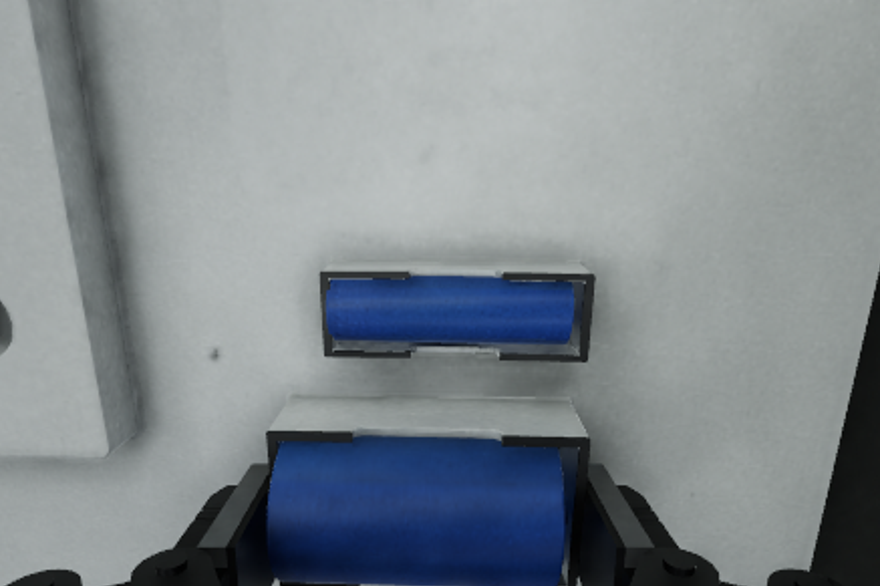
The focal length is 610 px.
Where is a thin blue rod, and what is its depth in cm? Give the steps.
Pixel: (530, 303)
Edge pixels: (326, 310), (573, 310)
Apparent size = 573 - 326 = 247 px
Real size ≈ 4.9 cm
Depth = focal length × real size / apparent size = 610 × 4.9 / 247 = 12.1 cm
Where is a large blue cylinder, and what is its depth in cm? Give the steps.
Pixel: (337, 502)
Edge pixels: (268, 506), (567, 516)
Apparent size = √((567 - 268)² + (516 - 506)²) = 299 px
Real size ≈ 5.8 cm
Depth = focal length × real size / apparent size = 610 × 5.8 / 299 = 11.8 cm
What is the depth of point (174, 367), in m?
0.144
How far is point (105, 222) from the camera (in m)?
0.133
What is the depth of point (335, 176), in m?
0.129
